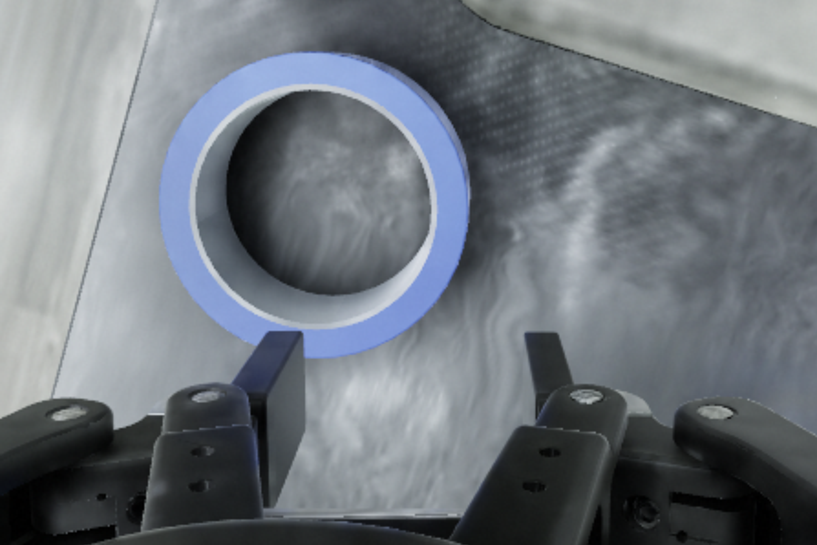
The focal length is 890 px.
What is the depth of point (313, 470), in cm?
35.2
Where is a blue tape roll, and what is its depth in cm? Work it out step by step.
Location: (368, 322)
Edge pixels: (159, 204), (469, 204)
Size in the image = 469 − 159 = 310 px
Actual size ≈ 10.5 cm
Depth = focal length × actual size ÷ size in the image = 890 × 10.5 ÷ 310 = 30.1 cm
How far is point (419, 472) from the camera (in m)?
0.351
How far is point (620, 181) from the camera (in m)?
0.336
